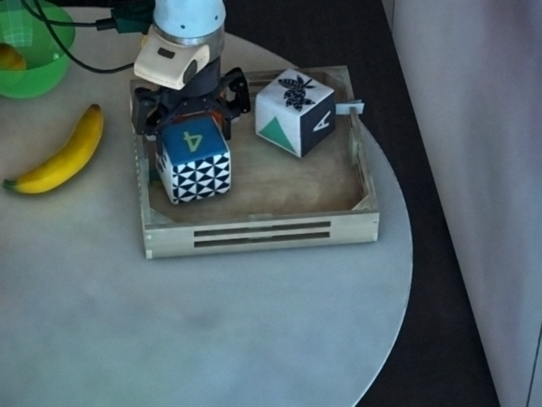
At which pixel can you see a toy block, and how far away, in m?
(188, 156), 2.398 m

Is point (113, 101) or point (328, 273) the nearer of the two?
point (328, 273)

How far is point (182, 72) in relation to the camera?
7.334ft

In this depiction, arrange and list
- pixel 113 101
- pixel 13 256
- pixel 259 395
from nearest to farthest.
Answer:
pixel 259 395 < pixel 13 256 < pixel 113 101

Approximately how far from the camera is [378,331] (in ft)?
7.582

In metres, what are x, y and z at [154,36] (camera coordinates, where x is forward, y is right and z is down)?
(2.265, -0.142, -0.203)

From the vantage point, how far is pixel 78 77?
262.1 cm

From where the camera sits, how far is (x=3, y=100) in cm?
258.5

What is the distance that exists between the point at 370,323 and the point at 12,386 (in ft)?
1.469

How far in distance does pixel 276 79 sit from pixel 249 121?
0.084m

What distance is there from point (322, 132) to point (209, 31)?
1.043 ft

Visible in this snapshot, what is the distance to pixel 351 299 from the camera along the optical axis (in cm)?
234.7

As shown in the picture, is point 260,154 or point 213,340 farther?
point 260,154

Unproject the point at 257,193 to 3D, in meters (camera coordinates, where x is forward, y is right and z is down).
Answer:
(2.463, -0.018, -0.013)

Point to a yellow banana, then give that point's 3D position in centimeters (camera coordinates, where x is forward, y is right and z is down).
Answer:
[54,171], at (244.3, -28.4, -4.2)

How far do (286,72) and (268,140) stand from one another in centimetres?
9.5

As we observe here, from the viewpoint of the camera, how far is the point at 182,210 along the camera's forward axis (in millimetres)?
2440

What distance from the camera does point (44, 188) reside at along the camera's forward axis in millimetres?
2445

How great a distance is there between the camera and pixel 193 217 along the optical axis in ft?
7.974
